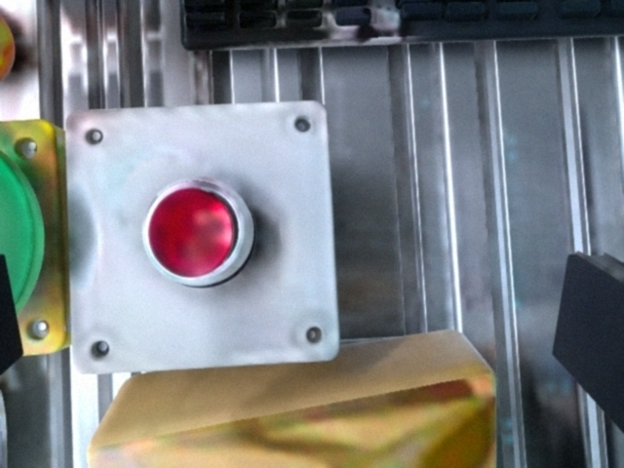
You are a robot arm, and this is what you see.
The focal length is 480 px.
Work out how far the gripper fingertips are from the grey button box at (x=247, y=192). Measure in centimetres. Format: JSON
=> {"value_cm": 3}
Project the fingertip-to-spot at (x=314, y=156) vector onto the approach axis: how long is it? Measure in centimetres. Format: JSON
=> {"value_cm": 3}
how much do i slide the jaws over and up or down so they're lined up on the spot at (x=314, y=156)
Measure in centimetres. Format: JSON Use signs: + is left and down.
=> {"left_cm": -1, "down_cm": -2}
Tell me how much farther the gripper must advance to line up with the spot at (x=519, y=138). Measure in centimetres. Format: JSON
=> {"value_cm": 12}
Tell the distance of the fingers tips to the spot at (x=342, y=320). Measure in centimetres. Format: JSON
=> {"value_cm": 11}
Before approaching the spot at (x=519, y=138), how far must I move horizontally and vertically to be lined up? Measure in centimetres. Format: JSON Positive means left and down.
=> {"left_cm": -10, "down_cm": -1}
